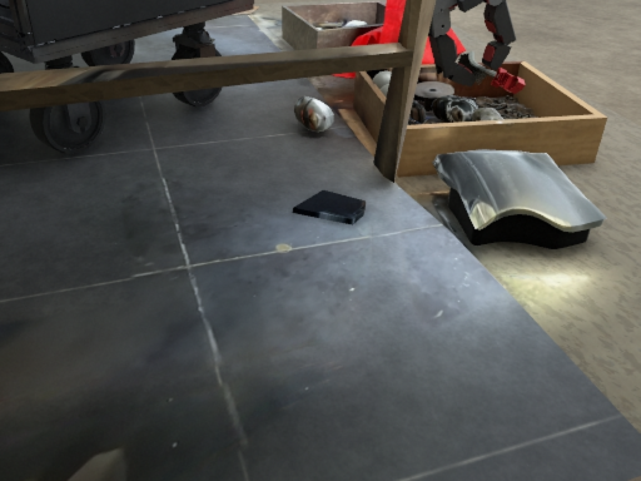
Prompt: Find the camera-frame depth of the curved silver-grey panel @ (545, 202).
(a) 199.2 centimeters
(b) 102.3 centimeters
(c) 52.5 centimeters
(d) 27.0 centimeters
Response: b

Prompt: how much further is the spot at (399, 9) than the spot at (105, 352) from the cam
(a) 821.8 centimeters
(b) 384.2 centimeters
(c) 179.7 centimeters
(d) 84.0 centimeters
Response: d

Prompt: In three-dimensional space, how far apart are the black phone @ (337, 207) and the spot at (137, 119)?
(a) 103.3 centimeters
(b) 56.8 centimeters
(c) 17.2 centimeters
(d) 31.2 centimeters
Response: b

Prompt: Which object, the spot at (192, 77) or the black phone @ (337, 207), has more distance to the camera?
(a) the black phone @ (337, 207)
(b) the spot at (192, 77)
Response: a

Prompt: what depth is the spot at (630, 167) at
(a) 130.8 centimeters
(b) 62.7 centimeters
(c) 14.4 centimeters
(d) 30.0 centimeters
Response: a

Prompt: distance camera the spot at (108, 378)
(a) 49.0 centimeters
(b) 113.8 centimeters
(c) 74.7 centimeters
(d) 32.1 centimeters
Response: c

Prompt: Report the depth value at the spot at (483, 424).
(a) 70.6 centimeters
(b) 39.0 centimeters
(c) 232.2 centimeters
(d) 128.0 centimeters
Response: a

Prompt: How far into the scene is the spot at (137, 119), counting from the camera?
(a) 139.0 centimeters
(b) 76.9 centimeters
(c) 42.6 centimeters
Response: a

